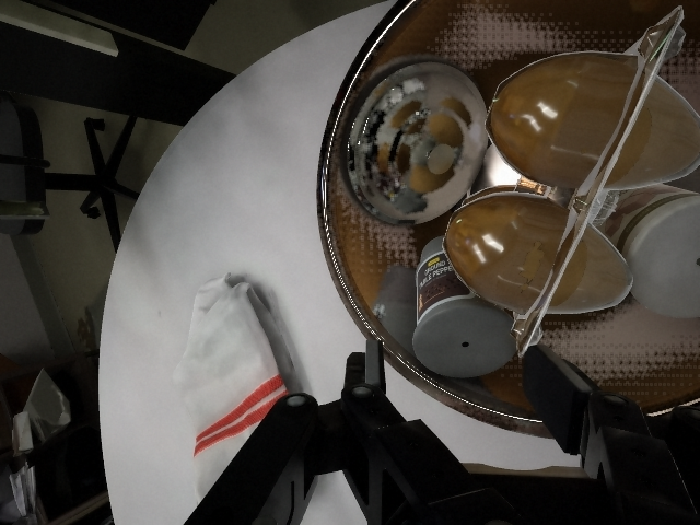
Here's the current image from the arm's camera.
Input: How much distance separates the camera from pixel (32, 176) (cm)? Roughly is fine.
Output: 132 centimeters
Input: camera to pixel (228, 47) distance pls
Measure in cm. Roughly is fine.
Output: 139 centimeters
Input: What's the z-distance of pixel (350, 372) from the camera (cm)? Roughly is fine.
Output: 14 centimeters
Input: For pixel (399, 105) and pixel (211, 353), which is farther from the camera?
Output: pixel (211, 353)
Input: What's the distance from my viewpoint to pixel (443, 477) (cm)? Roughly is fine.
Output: 8 centimeters
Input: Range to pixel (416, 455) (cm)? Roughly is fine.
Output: 8 centimeters
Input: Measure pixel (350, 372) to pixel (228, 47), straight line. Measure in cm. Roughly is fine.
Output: 154 centimeters
